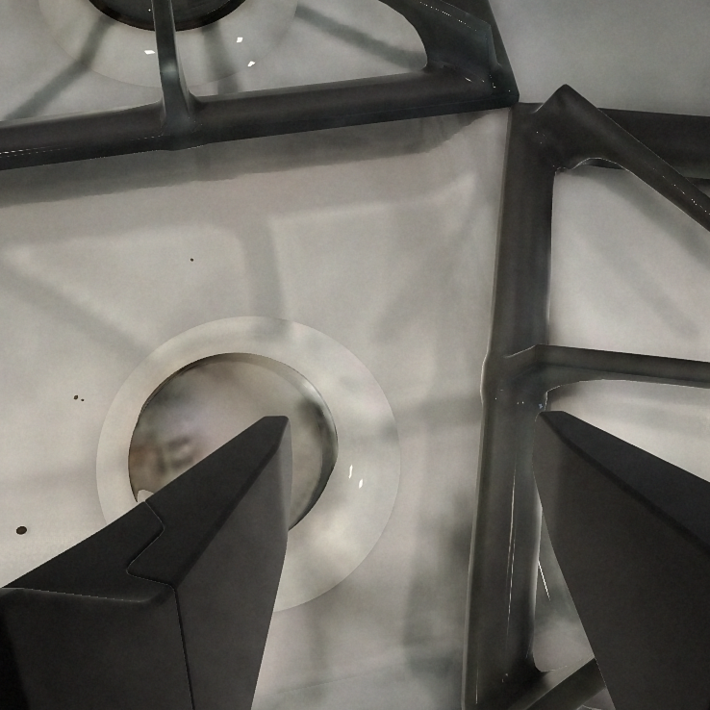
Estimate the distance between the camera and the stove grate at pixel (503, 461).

About 218 mm

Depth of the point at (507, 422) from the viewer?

About 222 mm

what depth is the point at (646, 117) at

About 260 mm

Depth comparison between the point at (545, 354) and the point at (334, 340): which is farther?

The point at (334, 340)

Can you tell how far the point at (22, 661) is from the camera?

About 38 mm

